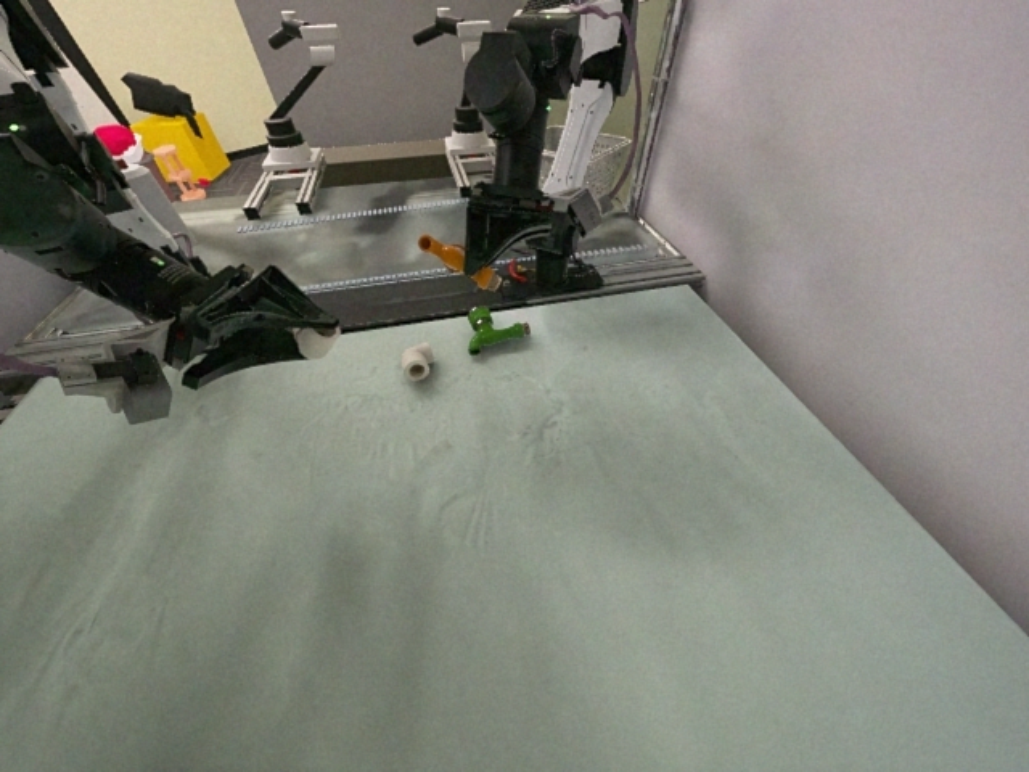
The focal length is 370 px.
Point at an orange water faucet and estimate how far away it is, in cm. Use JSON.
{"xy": [457, 256], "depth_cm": 46.7}
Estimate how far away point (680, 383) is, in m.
0.56
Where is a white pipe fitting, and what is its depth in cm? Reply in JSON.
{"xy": [410, 357], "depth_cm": 54.6}
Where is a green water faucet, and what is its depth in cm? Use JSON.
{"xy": [481, 325], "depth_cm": 61.0}
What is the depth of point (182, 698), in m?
0.32
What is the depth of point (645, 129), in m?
0.83
